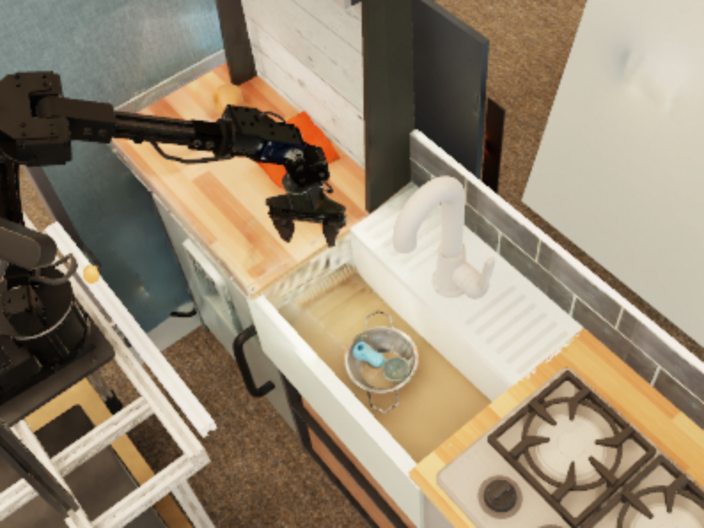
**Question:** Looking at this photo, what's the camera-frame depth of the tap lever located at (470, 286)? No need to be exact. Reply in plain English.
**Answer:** Around 42in.

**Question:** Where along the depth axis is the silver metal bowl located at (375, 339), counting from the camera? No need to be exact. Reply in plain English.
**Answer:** Close to 47in.

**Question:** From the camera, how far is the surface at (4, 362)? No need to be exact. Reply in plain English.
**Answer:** Roughly 41in from the viewpoint.

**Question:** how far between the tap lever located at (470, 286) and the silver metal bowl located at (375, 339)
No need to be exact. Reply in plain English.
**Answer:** 7in

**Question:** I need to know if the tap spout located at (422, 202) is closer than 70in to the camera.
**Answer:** Yes

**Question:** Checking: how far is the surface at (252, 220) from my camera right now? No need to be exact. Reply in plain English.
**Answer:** That's 48in.

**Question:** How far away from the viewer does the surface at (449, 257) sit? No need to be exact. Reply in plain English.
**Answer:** The depth is 42in.

